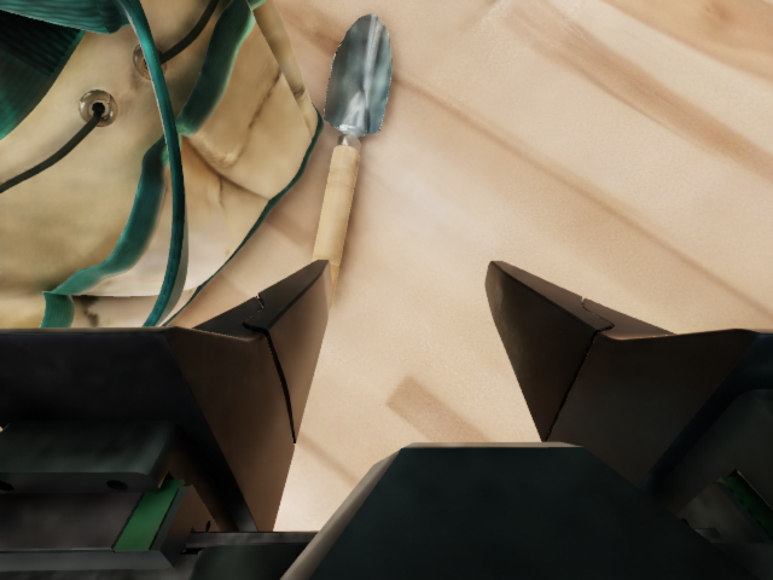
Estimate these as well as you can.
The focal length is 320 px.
Is pixel (612, 114) beyond where the jaws end up after a 2 inches advance along their pointing direction? Write 1 for yes and 0 for no. Answer: 1
Need the left-right offset of pixel (284, 71) wrt the fingertips. Answer: 2.0 inches left
Which side of the fingers is pixel (679, 71) on, and how far over? Answer: 6.2 inches right
Which way is the trowel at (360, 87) from the fingertips, left or right, and how far? Answer: 0.9 inches left
From the wrist camera, does pixel (612, 114) show up left or right of the gripper? Answer: right
